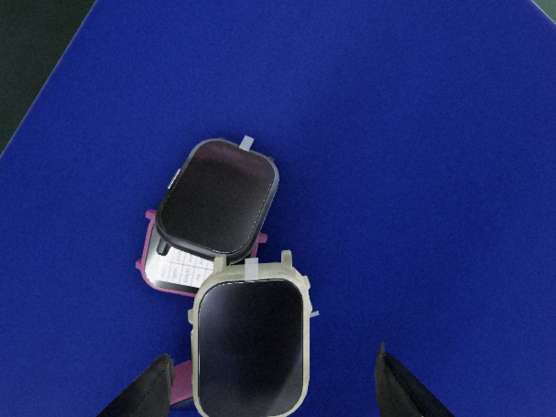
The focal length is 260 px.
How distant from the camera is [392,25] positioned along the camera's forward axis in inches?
5.00

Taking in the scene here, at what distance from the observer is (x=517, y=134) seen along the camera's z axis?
5.58 inches

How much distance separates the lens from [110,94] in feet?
0.398

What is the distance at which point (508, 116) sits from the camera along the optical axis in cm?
14.0

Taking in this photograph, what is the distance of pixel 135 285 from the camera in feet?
0.448

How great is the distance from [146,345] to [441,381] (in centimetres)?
17.3

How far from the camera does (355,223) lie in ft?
0.465

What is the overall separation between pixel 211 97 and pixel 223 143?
0.089 ft

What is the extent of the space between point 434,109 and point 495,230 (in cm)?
7.8

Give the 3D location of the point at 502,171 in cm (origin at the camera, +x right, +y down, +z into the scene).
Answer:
(12.5, -2.1, 14.5)

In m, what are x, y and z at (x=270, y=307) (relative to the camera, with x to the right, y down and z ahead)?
(-0.002, 0.033, 0.091)

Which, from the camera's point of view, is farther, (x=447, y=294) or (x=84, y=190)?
(x=447, y=294)

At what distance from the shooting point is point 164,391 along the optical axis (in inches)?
3.24

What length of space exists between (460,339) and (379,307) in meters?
0.056

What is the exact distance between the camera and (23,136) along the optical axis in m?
0.121

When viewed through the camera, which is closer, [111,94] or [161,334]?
[111,94]

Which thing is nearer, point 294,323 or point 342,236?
point 294,323
